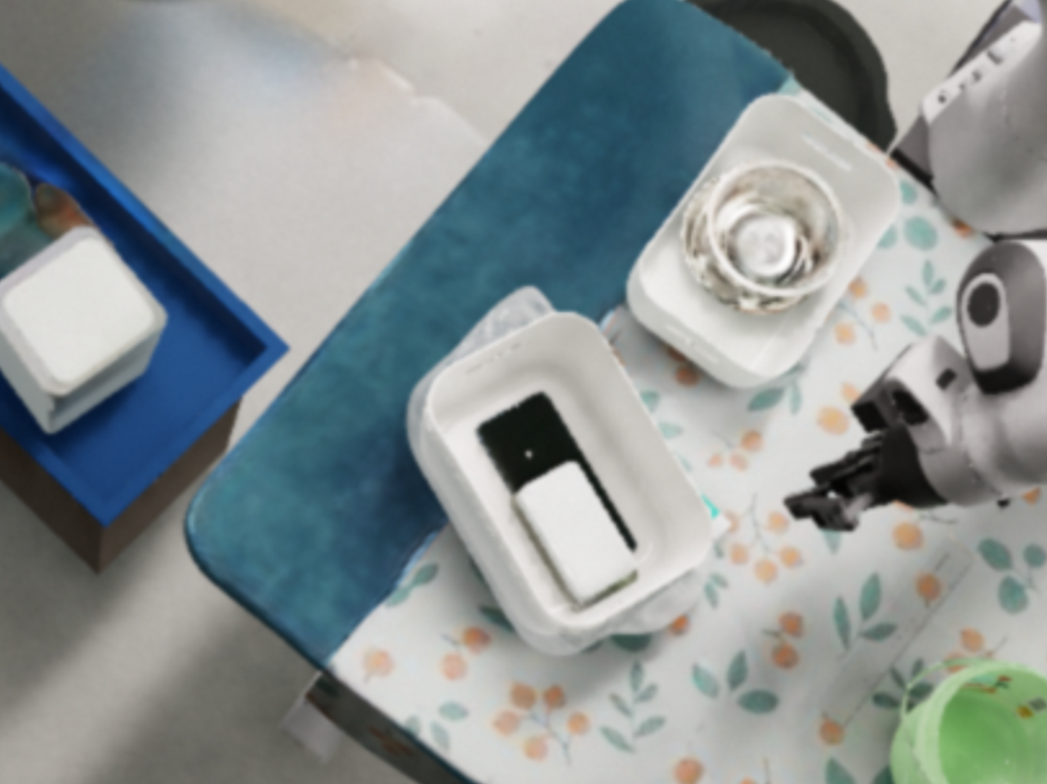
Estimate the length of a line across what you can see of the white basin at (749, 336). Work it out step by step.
Actual span ≈ 24.5 cm
Edge pixels: (684, 355), (843, 136)
Apparent span = √((843 − 684)² + (355 − 136)²) = 271 px
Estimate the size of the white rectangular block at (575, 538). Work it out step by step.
Actual span ≈ 11.6 cm
Edge pixels: (539, 477), (609, 595)
Apparent span = √((609 − 539)² + (595 − 477)²) = 137 px
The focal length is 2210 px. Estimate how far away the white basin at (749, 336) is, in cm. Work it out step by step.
Depth = focal length × actual span / apparent span = 2210 × 24.5 / 271 = 199.8 cm
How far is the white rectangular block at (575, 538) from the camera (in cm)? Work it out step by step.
Depth = focal length × actual span / apparent span = 2210 × 11.6 / 137 = 187.1 cm
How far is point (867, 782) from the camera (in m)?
1.895
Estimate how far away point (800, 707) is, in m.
1.901
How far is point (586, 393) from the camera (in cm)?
191.2
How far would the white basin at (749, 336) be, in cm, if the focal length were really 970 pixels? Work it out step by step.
Depth = focal length × actual span / apparent span = 970 × 24.5 / 271 = 87.7 cm
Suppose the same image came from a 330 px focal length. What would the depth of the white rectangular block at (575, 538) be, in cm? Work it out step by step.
Depth = focal length × actual span / apparent span = 330 × 11.6 / 137 = 27.9 cm
